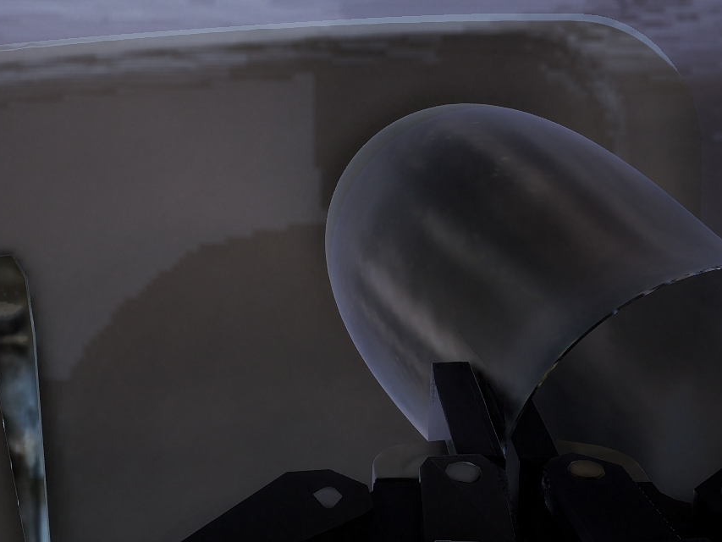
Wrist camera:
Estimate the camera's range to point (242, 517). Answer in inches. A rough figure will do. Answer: Roughly 4 inches.
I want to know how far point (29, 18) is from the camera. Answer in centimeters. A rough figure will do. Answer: Roughly 19 centimeters.
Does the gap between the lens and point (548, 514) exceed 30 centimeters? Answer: No.
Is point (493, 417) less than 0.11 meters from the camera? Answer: No.
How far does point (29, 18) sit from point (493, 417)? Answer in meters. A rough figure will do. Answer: Roughly 0.13 meters.
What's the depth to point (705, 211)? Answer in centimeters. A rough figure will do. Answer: Roughly 27 centimeters.
